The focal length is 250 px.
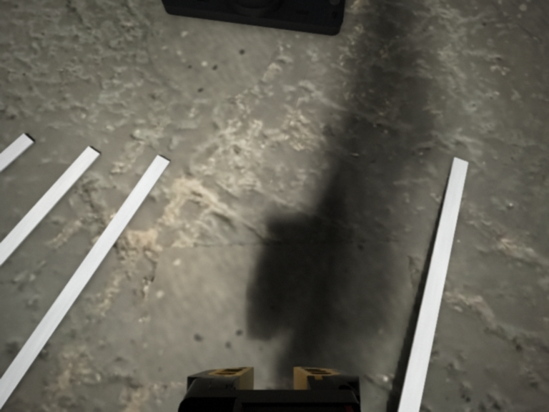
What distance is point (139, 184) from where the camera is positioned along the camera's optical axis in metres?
0.235

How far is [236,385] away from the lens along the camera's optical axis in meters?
0.116

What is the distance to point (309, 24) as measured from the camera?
26.9 centimetres

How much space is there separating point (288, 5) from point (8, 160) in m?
0.323

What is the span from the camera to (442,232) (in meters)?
0.222

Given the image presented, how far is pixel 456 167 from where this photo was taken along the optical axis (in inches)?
9.53

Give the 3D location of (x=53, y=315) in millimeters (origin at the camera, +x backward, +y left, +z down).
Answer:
(-208, 183, 91)

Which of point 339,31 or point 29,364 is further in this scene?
point 339,31

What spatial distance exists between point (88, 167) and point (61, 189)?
31 mm

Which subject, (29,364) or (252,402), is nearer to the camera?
(252,402)

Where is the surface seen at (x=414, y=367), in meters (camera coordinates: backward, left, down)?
(-0.189, -0.106, 0.122)

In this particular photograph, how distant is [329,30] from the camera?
0.894ft

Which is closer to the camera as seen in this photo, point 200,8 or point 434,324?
point 434,324

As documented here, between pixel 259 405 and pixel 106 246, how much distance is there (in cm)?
19.5

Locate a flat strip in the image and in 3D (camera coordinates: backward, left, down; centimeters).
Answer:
[156, 168], at (-23.9, 11.3, -3.6)

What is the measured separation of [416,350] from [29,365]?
1.002 feet

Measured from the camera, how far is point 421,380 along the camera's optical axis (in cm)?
18.7

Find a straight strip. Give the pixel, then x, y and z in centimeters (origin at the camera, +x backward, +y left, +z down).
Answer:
[412, 385], at (-18.6, -10.3, 13.3)

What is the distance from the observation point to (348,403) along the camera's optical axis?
0.314 ft
